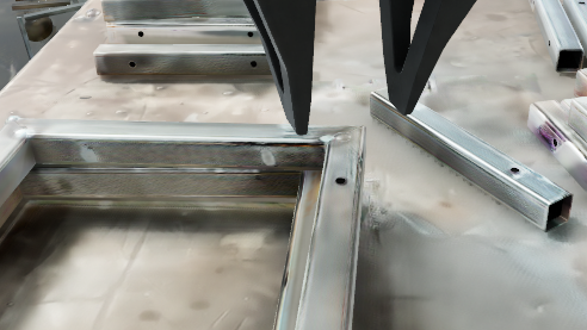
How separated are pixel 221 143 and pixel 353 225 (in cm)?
8.1

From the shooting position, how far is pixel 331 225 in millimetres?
246

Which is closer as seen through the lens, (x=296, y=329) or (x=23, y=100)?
(x=296, y=329)

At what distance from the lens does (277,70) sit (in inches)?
9.67

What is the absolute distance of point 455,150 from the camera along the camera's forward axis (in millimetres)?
330

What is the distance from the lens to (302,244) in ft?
0.86

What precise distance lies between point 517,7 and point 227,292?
348 mm

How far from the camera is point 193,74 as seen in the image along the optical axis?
0.44 m

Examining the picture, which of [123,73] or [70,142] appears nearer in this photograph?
[70,142]

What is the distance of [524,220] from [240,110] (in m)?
0.17

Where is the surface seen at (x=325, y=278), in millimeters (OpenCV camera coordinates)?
(10, 35, 224)

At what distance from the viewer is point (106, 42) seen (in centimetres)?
49.2

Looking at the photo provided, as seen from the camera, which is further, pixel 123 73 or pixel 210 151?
pixel 123 73

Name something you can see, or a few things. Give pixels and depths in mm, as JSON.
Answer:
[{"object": "loose steel tube", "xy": [544, 213], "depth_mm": 289}]

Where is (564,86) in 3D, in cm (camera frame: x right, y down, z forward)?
(15.9, -4.6, 40.9)

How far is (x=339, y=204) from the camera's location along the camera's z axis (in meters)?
0.26

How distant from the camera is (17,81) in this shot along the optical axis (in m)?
0.44

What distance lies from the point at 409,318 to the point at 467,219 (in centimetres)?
6.7
